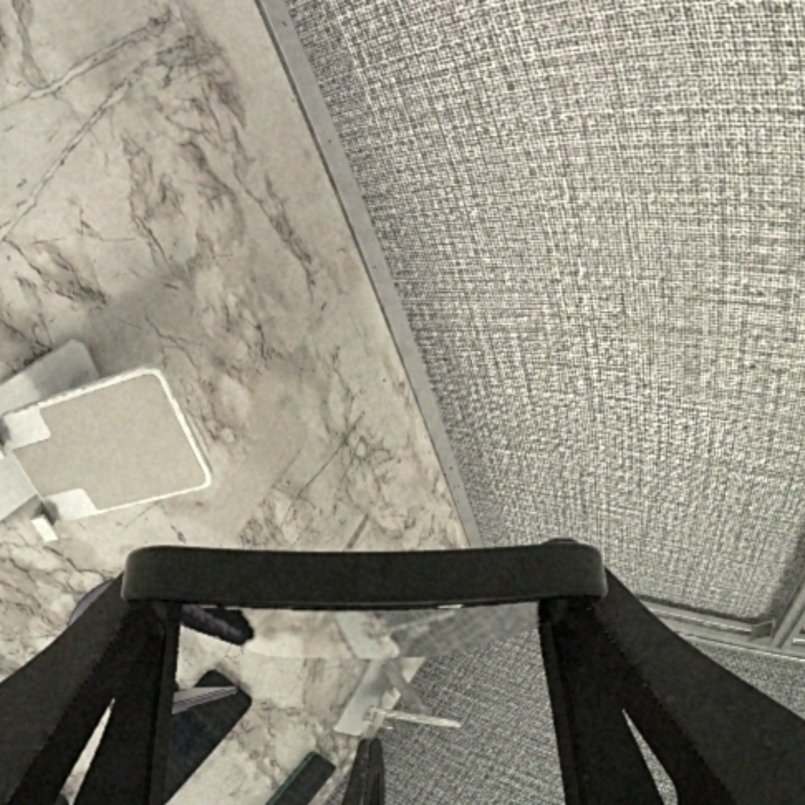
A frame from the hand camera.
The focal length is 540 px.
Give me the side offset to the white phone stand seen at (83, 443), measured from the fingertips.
Left 122 mm.
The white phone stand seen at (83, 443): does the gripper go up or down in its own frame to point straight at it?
Down.
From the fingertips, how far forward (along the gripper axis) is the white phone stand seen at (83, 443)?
Around 108 mm.
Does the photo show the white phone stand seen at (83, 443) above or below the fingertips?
Above.
